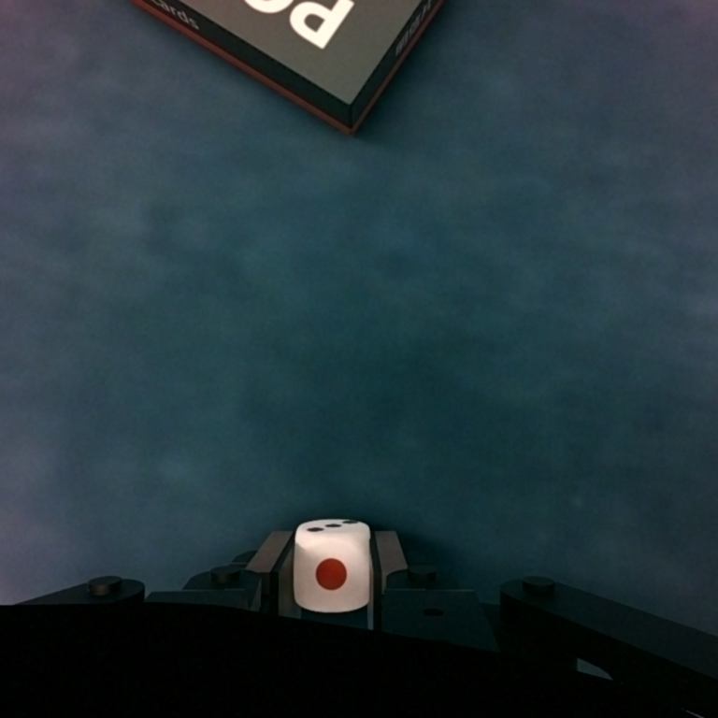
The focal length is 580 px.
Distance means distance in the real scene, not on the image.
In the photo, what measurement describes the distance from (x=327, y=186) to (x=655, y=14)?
0.099 m

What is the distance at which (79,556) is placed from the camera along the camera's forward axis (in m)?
0.147

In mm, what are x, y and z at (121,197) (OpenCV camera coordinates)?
(-63, -42, 154)

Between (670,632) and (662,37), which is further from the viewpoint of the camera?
(662,37)

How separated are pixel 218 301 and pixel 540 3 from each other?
0.384 feet

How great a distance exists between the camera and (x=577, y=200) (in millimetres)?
152

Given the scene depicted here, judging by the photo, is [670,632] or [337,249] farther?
[337,249]

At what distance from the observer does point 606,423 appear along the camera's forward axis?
14.8 centimetres

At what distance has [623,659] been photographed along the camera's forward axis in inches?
2.87

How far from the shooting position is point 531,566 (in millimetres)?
146

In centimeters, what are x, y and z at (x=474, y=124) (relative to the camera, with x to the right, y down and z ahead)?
(3.0, -6.2, 15.4)

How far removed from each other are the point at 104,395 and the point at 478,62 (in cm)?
13.1

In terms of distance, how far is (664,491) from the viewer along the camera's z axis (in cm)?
14.7

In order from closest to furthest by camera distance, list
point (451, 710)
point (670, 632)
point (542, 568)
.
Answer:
point (451, 710) → point (670, 632) → point (542, 568)

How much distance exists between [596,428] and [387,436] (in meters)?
0.053

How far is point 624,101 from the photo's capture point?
154 mm

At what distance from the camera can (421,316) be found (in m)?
0.151
